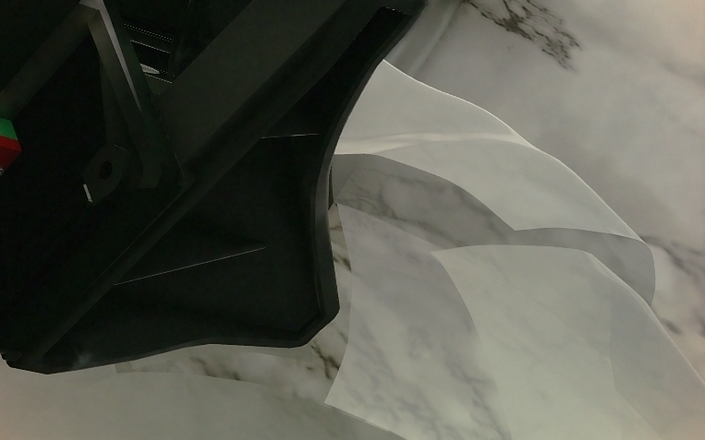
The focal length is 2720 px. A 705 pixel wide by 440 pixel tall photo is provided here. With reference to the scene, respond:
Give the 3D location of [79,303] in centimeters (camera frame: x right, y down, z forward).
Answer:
(-4.6, 1.4, 45.8)

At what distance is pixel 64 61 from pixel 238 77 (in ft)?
0.141

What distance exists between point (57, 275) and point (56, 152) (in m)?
0.023

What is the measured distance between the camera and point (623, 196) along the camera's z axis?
0.812 m

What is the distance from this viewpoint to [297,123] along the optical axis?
0.451 metres

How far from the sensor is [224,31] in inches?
17.51

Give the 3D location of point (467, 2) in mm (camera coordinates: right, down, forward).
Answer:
(37, -70, 869)

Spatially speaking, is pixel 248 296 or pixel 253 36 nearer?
pixel 253 36

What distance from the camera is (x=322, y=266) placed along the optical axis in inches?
20.04

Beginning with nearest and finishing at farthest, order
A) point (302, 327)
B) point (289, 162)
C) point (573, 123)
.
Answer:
point (289, 162) < point (302, 327) < point (573, 123)

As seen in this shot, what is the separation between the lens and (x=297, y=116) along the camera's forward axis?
45.3 centimetres

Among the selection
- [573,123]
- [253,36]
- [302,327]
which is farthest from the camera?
[573,123]

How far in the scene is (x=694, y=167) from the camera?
817mm

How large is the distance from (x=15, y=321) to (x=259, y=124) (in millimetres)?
57

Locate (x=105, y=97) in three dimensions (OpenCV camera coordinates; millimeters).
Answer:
(-42, -21, 459)

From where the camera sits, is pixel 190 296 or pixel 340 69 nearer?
pixel 340 69

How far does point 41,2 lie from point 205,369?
0.337 m

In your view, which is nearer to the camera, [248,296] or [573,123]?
[248,296]

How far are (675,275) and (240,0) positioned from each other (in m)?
0.167

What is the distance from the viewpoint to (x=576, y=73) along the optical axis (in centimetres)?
84.6

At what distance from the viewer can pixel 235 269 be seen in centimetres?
50.3

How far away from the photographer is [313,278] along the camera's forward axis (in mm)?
517

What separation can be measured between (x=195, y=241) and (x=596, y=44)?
1.273ft
